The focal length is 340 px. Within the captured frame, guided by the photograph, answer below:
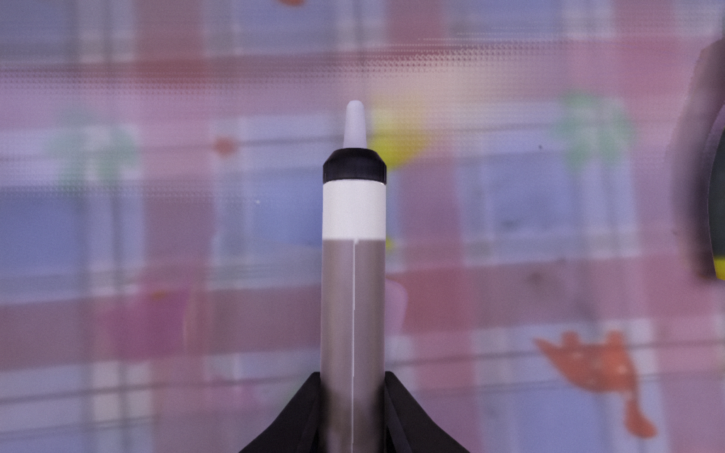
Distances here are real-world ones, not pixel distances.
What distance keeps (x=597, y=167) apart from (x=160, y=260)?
0.20m

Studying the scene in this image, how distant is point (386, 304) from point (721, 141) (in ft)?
0.52

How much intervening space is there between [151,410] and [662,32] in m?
0.28

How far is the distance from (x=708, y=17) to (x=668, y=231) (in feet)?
0.34

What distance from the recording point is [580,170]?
0.15 metres

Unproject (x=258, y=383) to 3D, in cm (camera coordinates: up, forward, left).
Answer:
(-6.7, 14.5, 4.5)

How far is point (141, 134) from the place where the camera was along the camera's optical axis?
0.14 metres

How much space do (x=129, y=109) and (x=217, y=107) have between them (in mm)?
37

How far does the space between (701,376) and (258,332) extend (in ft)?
0.64

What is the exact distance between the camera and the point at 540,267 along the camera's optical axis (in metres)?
0.15

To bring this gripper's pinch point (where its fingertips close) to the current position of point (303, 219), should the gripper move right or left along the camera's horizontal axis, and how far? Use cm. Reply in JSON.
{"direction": "left", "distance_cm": 2.3}

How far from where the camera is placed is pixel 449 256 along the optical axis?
0.15 metres

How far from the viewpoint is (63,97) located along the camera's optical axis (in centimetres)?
14.4

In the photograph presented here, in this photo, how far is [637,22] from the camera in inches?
6.17

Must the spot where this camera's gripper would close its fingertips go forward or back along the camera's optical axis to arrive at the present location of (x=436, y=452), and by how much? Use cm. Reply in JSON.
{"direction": "back", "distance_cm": 4.6}

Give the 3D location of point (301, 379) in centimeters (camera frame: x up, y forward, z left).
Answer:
(-6.6, 14.5, 2.6)

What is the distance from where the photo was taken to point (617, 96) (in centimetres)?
15.5

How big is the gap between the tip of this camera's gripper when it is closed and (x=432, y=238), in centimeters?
7.1

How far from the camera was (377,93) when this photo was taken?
0.498 feet

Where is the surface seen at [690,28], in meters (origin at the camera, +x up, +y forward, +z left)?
(0.092, 0.157, -0.152)

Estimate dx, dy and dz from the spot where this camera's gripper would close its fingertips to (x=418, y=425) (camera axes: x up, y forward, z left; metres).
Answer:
(0.009, -0.036, -0.015)

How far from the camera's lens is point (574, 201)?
6.00 inches
